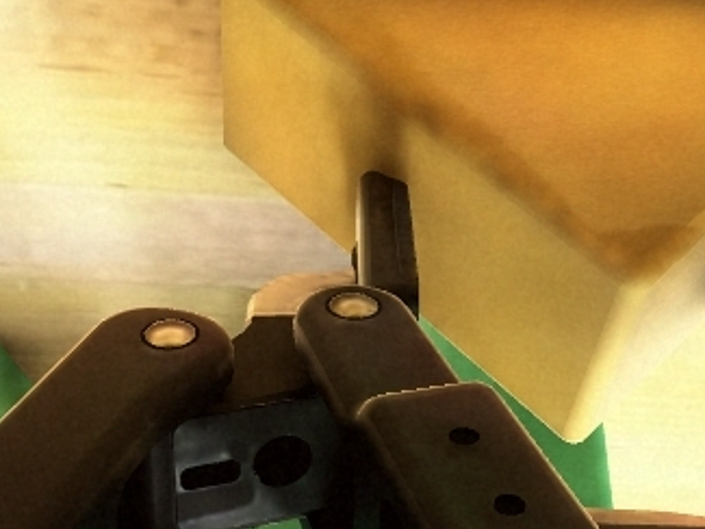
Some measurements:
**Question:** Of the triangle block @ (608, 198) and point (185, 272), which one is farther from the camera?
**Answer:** point (185, 272)

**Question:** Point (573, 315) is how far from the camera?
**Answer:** 142 mm

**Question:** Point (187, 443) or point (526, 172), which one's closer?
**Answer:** point (187, 443)

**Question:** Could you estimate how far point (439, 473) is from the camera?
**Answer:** 88 mm

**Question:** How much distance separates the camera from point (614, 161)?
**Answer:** 141 mm

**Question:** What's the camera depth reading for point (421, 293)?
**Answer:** 166 mm

